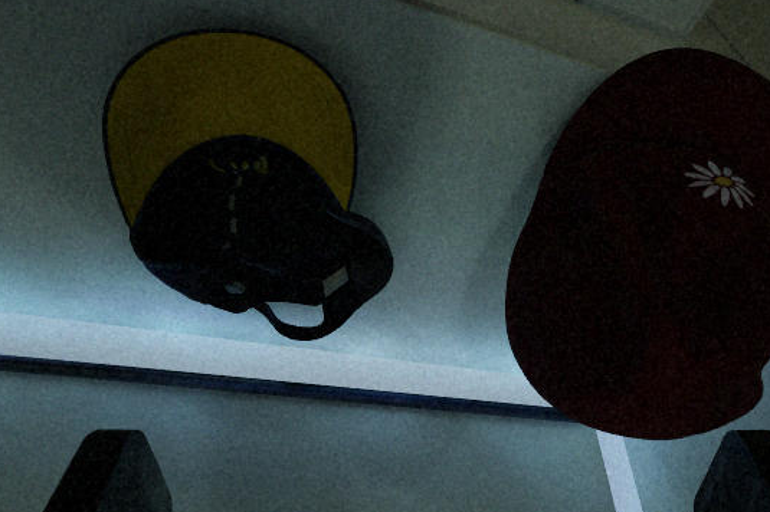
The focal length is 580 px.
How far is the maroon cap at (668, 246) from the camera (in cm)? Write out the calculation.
True size ≈ 27.0 cm
Edge pixels: (599, 429), (739, 62)
Apparent size = √((739 − 599)² + (429 − 62)²) = 393 px
Distance from the camera = focal length × true size / apparent size = 580 × 27.0 / 393 = 39.8 cm
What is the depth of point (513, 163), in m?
0.469
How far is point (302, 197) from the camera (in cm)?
48.4
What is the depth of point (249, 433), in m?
0.590
